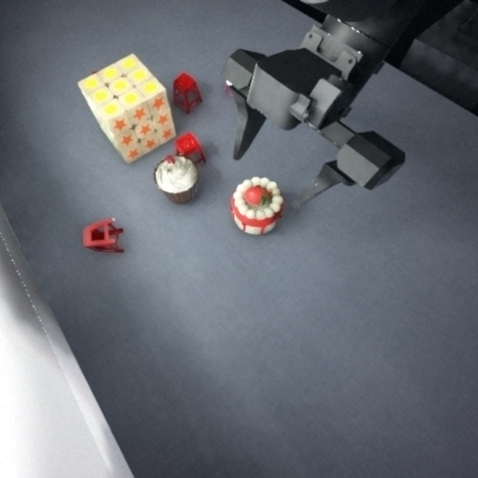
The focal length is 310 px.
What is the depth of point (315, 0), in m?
0.17
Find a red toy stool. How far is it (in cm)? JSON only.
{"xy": [91, 238], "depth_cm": 38.5}
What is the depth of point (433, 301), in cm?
35.1
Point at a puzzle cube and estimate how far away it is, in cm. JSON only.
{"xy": [137, 128], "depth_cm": 42.0}
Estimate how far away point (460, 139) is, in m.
0.43
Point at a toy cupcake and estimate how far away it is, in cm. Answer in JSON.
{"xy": [182, 181], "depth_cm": 37.9}
